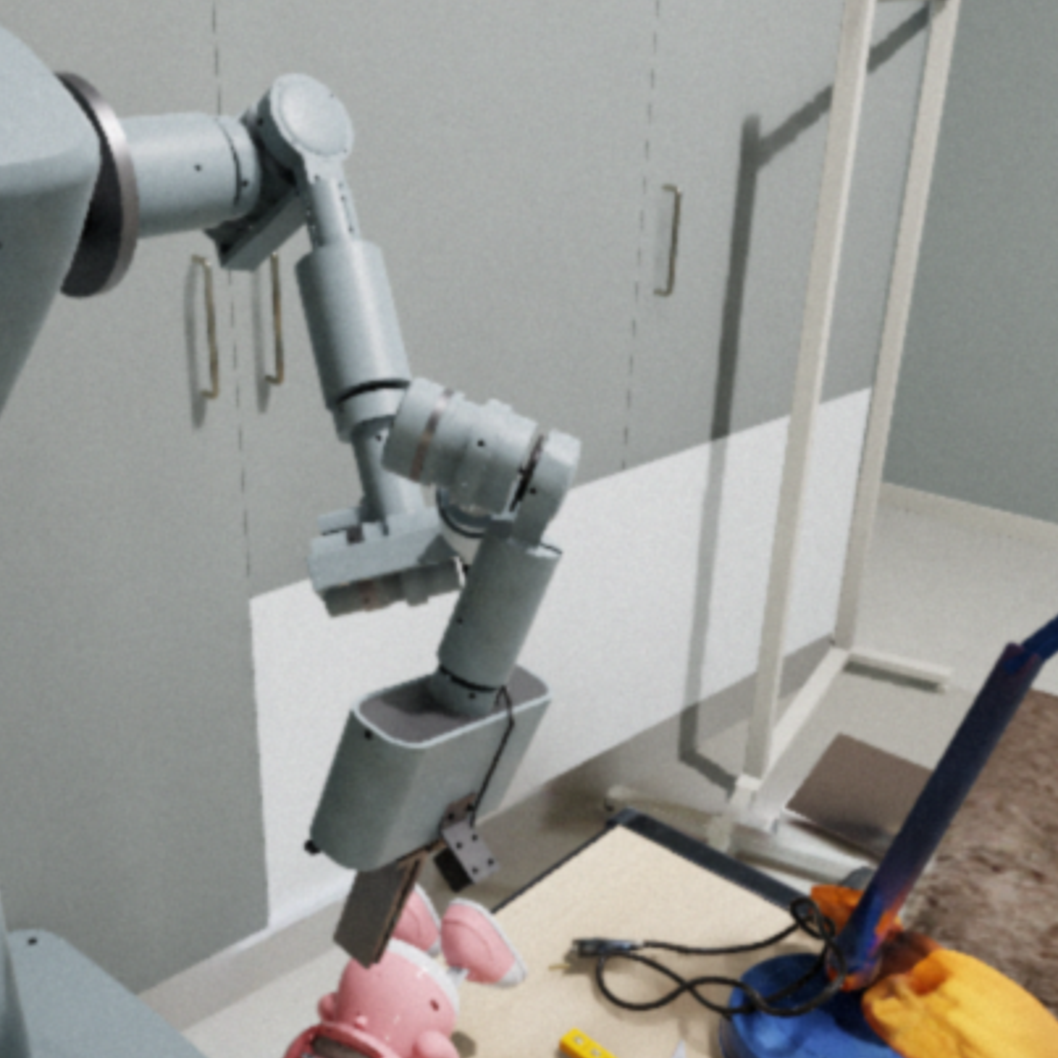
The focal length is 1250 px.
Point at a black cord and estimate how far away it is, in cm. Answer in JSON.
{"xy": [602, 943], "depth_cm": 97.7}
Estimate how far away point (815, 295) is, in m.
2.07
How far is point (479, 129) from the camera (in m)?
1.75
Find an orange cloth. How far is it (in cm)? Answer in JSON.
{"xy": [925, 998], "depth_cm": 86.8}
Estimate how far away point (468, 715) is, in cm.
67.2
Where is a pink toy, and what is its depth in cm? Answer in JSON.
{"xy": [416, 1009], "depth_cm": 82.6}
